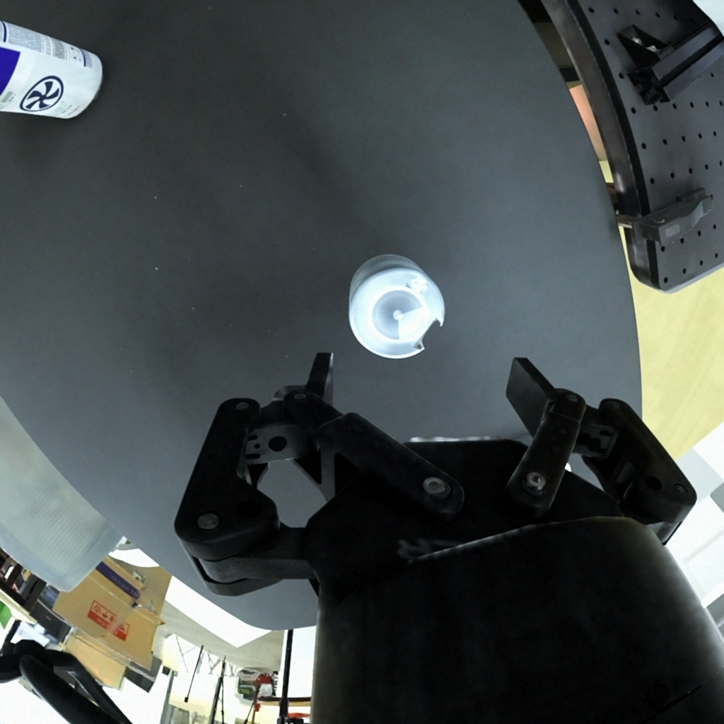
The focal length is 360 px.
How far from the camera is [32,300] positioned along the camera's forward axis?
9.60 inches

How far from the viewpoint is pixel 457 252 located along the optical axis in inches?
9.60

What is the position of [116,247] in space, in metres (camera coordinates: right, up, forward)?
(-0.200, 0.093, 0.232)

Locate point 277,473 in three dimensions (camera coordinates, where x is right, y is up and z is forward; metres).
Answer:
(-0.083, -0.109, 0.330)

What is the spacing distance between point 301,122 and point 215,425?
209mm

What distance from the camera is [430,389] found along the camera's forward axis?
0.292m

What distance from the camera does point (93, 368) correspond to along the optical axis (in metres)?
0.278

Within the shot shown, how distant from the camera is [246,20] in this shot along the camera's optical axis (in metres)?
0.162

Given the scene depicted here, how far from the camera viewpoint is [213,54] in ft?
0.566

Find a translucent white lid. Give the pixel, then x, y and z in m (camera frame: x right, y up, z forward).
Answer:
(406, 295), at (0.026, 0.039, 0.206)

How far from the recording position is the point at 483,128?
204mm

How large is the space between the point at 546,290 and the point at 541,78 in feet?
0.563

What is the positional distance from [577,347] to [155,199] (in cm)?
37.0

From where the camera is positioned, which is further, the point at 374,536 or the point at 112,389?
the point at 112,389

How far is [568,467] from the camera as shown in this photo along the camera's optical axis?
0.313m

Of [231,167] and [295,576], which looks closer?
[295,576]

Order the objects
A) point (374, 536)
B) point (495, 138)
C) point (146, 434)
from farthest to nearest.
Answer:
point (146, 434)
point (495, 138)
point (374, 536)

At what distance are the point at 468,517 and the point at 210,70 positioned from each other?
11.70 inches
